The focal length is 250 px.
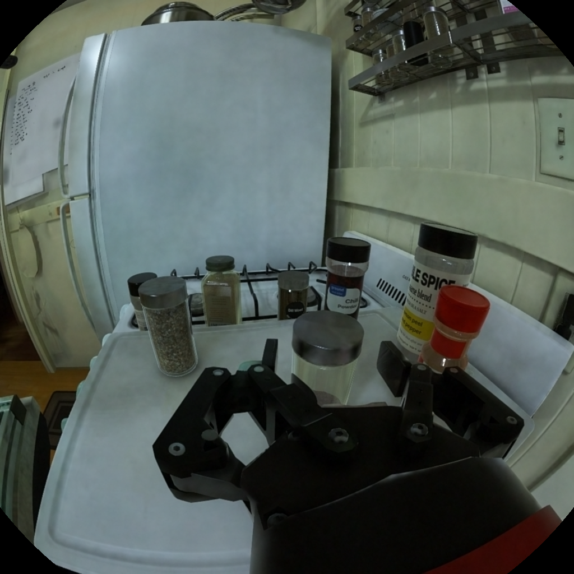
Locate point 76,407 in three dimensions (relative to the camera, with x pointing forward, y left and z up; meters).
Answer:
(0.156, 0.199, -0.113)

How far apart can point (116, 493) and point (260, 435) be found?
121 mm

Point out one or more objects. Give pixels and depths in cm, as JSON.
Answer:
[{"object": "white refrigerator", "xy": [78, 109], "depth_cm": 36.5}, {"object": "dark spice bottle", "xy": [348, 278], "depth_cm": 25.7}, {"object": "yellowish spice jar", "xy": [216, 311], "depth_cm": 34.5}]

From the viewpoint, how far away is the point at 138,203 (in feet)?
1.75

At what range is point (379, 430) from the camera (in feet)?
0.25

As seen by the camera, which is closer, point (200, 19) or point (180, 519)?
point (180, 519)

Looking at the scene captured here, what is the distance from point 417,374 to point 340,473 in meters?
0.07

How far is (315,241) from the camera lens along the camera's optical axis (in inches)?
28.38

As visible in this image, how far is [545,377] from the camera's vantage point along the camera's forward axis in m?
0.16

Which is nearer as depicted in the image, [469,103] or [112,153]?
[469,103]

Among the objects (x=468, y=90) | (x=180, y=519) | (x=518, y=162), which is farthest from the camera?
(x=468, y=90)

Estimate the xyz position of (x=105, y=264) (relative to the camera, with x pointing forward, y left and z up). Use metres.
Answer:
(0.556, 0.499, 0.062)

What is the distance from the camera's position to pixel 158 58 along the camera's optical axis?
38.7 cm

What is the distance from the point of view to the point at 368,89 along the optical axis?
1.496 feet

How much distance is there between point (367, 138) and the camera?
548 mm

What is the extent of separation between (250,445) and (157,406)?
0.299 ft

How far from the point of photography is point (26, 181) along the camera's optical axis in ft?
2.69

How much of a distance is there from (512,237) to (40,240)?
2.04 m
